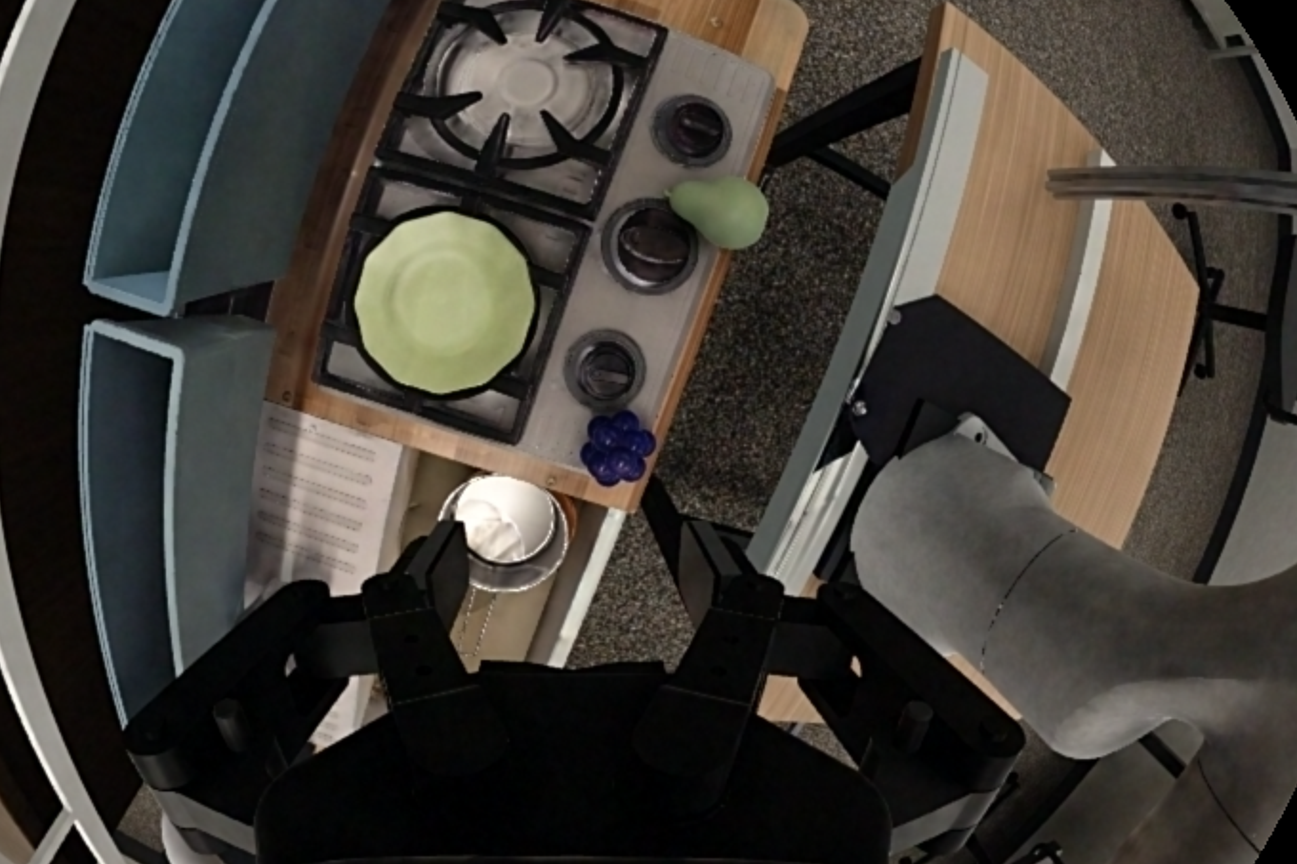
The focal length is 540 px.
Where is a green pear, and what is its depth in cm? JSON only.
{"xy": [737, 199], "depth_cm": 25.4}
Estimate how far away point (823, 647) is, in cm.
10.1
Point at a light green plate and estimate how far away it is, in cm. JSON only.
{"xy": [475, 304], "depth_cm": 27.8}
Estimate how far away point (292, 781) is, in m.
0.05
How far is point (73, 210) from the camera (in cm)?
19.5
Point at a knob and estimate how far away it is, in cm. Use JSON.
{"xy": [658, 237], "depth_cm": 27.6}
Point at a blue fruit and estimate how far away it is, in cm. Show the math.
Pixel: (622, 437)
Edge pixels: (579, 457), (655, 439)
Size in the image = √((655 - 579)² + (457 - 439)²) = 78 px
Real size ≈ 4.6 cm
Distance = focal length · real size / size in the image = 540 · 4.6 / 78 = 31.8 cm
